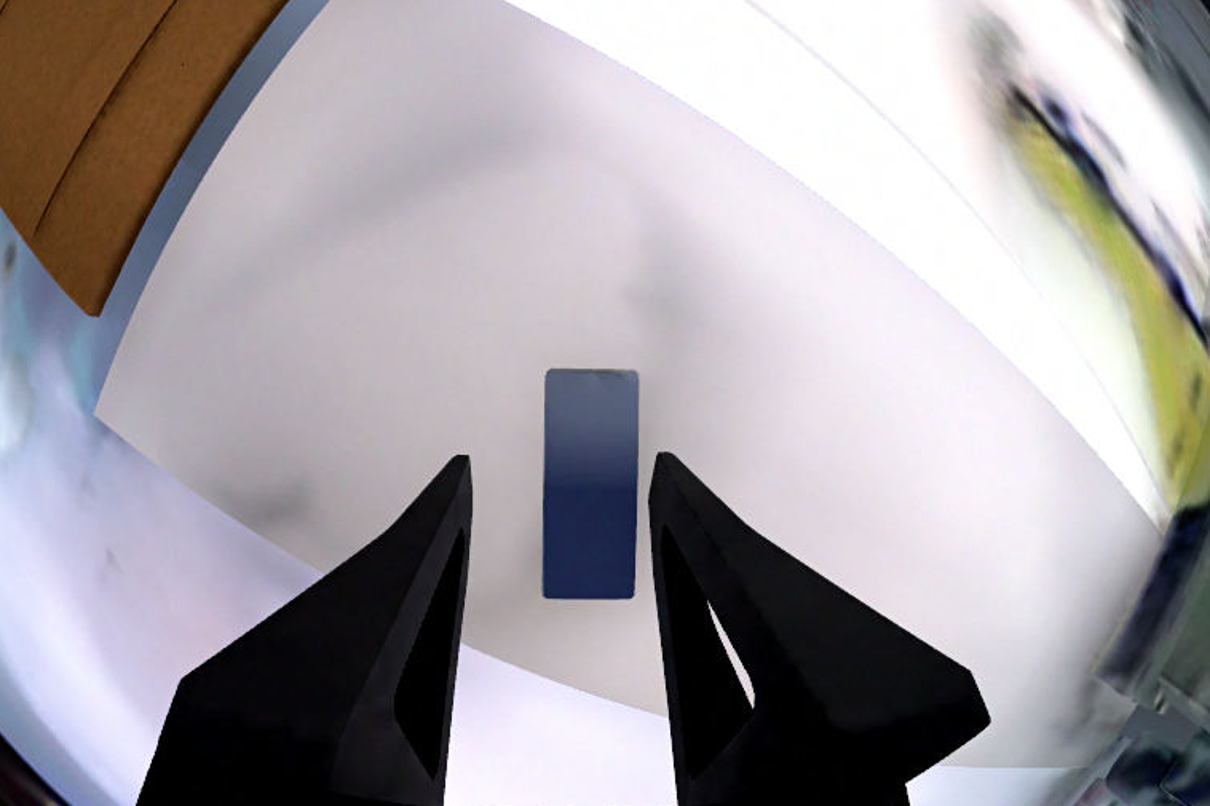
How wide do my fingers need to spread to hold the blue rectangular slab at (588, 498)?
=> 2.3 cm
